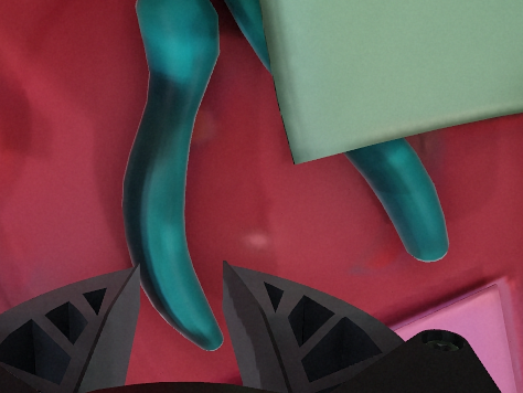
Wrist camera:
Of the spot at (351, 88) and the teal handled pliers at pixel (164, 265), the fingertips are closer to the teal handled pliers at pixel (164, 265).
In the pointing direction, the distance still to close between the jaws and the spot at (62, 225) is 2.7 cm.
Relative to the end effector, the spot at (62, 225) falls on the left.
